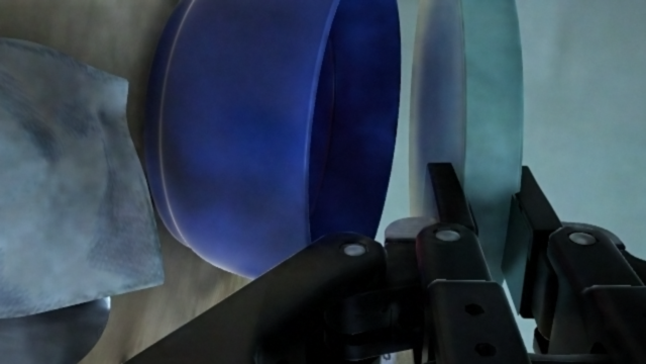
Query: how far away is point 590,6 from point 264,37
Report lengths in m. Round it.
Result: 0.31 m
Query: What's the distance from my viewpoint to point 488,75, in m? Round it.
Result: 0.15 m
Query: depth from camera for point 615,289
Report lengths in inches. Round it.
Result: 4 in
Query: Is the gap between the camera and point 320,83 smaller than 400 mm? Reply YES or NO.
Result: YES
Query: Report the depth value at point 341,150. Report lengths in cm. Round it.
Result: 26 cm
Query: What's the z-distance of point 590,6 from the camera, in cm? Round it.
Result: 40 cm
